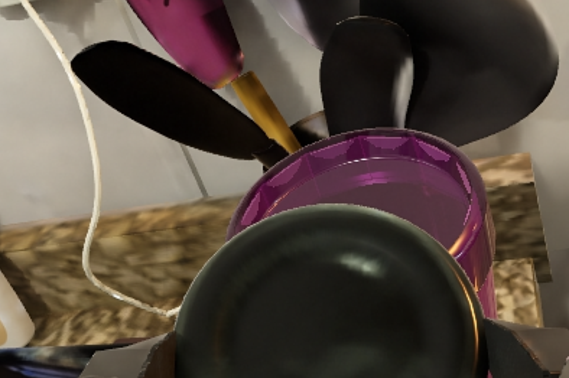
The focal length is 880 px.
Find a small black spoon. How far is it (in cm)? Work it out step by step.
Location: (355, 58)
Edge pixels: (319, 79), (412, 68)
Apparent size = sqrt((412 - 319)**2 + (79 - 68)**2) = 94 px
Physical size ~ 3.9 cm
Distance = focal length * physical size / apparent size = 880 * 3.9 / 94 = 36.5 cm
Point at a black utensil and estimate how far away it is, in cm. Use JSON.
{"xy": [127, 65], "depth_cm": 32.7}
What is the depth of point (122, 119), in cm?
54.0
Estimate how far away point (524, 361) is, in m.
0.179
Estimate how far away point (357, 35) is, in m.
0.329
